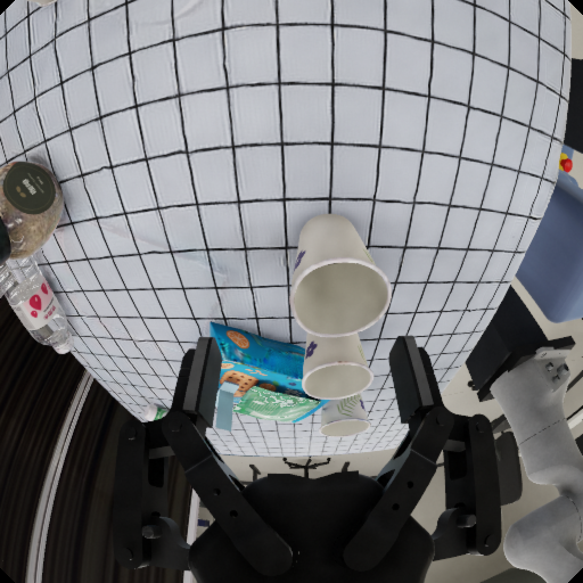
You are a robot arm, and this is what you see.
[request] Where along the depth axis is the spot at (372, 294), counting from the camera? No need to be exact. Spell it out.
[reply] twenty-one centimetres
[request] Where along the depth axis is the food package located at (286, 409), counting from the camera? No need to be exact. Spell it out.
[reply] thirty-five centimetres
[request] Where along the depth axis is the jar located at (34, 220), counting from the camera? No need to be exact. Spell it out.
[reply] sixteen centimetres
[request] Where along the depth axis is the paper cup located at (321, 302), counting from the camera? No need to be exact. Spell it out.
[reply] twenty-three centimetres
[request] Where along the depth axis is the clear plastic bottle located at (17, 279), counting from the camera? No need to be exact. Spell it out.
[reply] twenty-one centimetres
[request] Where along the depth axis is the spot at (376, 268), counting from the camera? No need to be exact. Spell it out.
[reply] sixteen centimetres
